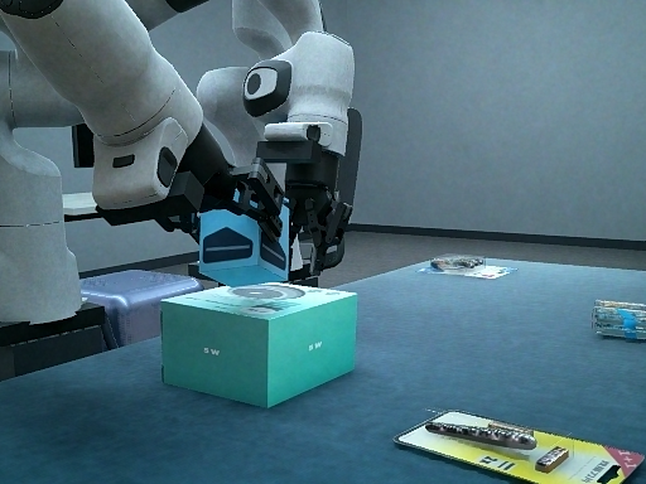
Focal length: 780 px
<question>how far apart the surface at (259, 139) and the clear jar located at (602, 320)</question>
<answer>70.7 centimeters.</answer>
<question>What's the camera-distance offset of the surface at (100, 288) beyond the surface at (273, 400)?</question>
<answer>51.1 centimeters.</answer>
<question>Need to know if the surface at (452, 444) is further from the camera than the surface at (47, 230).</question>
<answer>No.</answer>
<question>In three-dimensional space, how far apart are the surface at (273, 400) and the surface at (47, 230)?</question>
<answer>50.0 centimeters.</answer>
<question>Is the surface at (620, 310) located more distant from the camera compared to the surface at (259, 139)?</question>
<answer>No.</answer>
<question>What's the z-distance of the clear jar located at (602, 320) from the camera?</question>
<answer>103.5 centimeters.</answer>
<question>Estimate the real-world distance between the surface at (78, 332) and the surface at (620, 310).</question>
<answer>76.5 centimeters.</answer>
